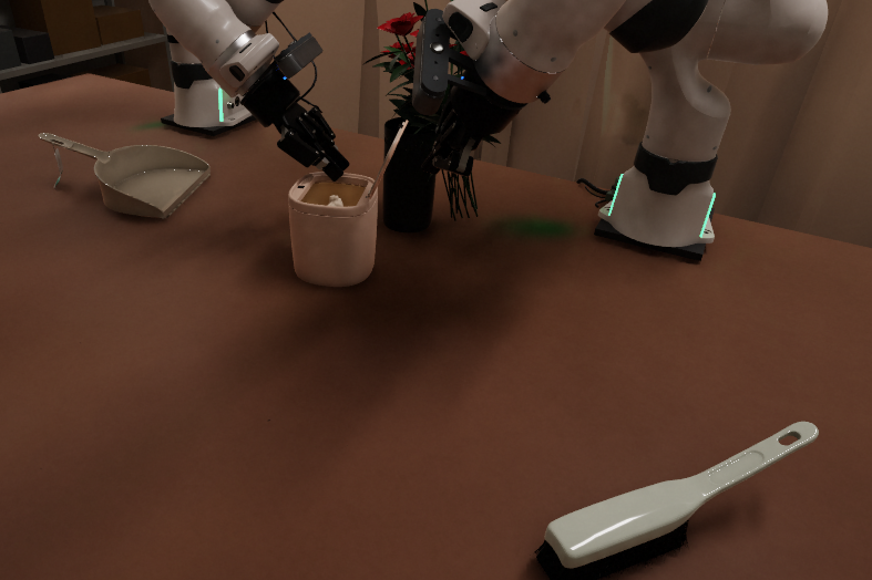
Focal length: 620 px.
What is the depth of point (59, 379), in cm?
73.0
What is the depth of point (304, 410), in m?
0.696
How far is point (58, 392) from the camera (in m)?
0.711
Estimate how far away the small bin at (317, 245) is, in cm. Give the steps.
Actual size: about 12.8 cm
Edge pixels: (293, 185), (377, 206)
Size in pixels = sqrt((377 - 293)^2 + (206 - 185)^2) = 87 px
Depth = focal length * actual size / size in pixels = 620 * 12.8 / 87 = 91.2 cm
